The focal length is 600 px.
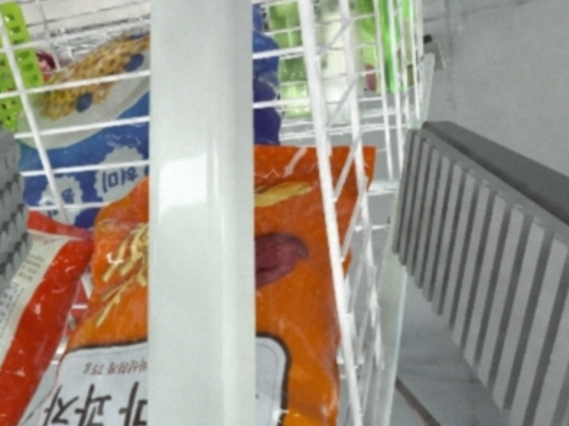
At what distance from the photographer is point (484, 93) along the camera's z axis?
115.2cm

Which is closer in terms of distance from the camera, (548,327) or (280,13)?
(548,327)

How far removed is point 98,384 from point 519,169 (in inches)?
8.35

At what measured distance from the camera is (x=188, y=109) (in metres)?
0.10

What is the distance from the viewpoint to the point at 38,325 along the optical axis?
0.31 meters

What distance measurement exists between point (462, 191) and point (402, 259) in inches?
0.97

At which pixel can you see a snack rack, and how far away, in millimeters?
(205, 185), 100 millimeters

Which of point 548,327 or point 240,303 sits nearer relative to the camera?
point 548,327

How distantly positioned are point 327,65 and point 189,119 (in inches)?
27.39

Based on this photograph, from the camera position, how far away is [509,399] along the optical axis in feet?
0.22

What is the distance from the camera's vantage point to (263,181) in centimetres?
29.8

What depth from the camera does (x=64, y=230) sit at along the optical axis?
349mm

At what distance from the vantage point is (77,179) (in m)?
0.42

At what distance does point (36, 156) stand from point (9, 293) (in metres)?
0.17

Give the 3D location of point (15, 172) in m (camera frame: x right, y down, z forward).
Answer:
(-0.044, -0.007, 0.095)

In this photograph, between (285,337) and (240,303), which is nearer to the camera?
(240,303)

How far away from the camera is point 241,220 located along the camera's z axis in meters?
0.10

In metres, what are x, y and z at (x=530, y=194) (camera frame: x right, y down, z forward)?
(0.027, -0.002, 0.070)
